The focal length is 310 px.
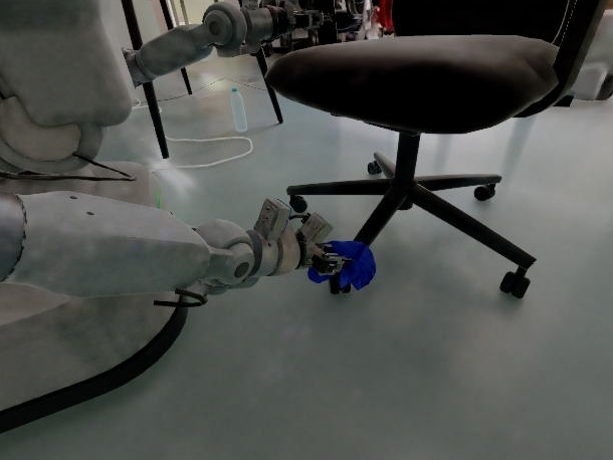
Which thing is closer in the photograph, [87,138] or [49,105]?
[49,105]

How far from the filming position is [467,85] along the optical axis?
389 millimetres

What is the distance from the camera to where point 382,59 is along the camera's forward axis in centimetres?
48.9

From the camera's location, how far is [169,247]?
12.53 inches

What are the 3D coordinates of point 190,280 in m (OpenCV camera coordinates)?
(-0.137, 0.060, 0.367)

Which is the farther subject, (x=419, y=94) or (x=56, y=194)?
(x=419, y=94)

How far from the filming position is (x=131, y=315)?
0.496 m

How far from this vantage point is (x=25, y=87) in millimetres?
421

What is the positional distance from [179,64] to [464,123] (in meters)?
0.655

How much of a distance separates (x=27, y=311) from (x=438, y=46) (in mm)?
717

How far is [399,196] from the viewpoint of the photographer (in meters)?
0.801

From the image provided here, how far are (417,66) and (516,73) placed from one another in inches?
5.15

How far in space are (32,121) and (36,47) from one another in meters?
0.101

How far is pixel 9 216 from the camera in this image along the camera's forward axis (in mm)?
221

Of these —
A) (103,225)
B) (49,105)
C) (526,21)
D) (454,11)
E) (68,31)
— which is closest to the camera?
(103,225)

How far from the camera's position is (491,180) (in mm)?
938

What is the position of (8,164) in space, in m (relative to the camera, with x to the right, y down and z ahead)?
(-0.460, -0.102, 0.477)
